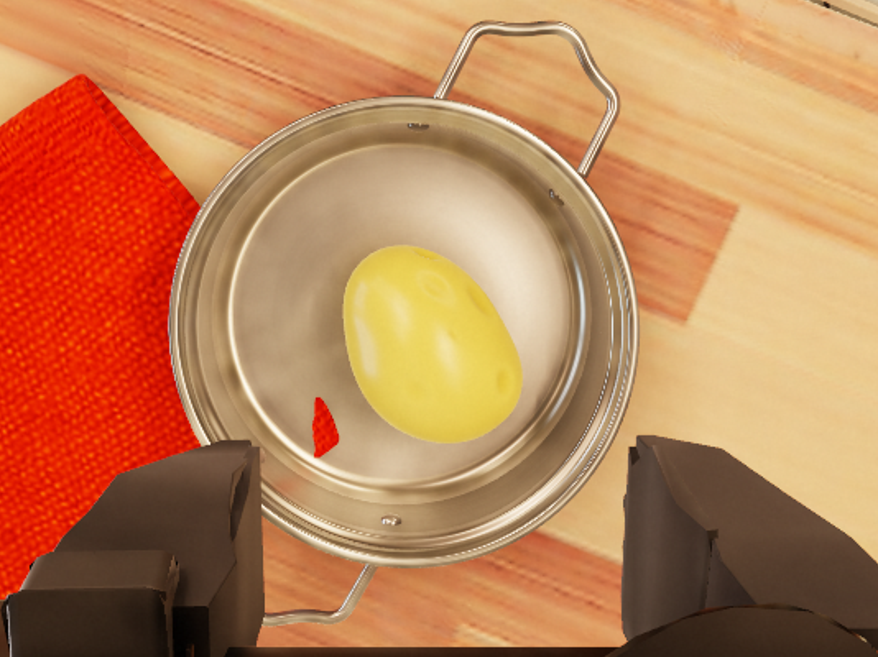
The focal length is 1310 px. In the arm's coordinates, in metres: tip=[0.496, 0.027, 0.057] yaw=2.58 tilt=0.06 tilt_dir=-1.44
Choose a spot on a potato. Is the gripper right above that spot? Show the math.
Potato: pixel (439, 353)
Spot straight below the gripper: (438, 340)
Gap right in the image ≈ 0.001 m
Gap up in the image ≈ -0.003 m
Image right, in the arm's axes = (cos(yaw), sin(yaw)) = (cos(2.58), sin(2.58)) = (-0.846, 0.533)
Image up, in the arm's axes = (-sin(yaw), cos(yaw)) = (-0.533, -0.846)
Move = gap right × image right + gap up × image up = 0.001 × (-0.846, 0.533) + (-0.003) × (-0.533, -0.846) = (0.001, 0.003) m
New position = tip + move = (0.496, 0.027) + (0.001, 0.003) = (0.497, 0.030) m
Distance to move = √(0.001² + 0.003²) = 0.003 m
Lined up (within 0.02 m)? 0.003 < 0.02, so yes
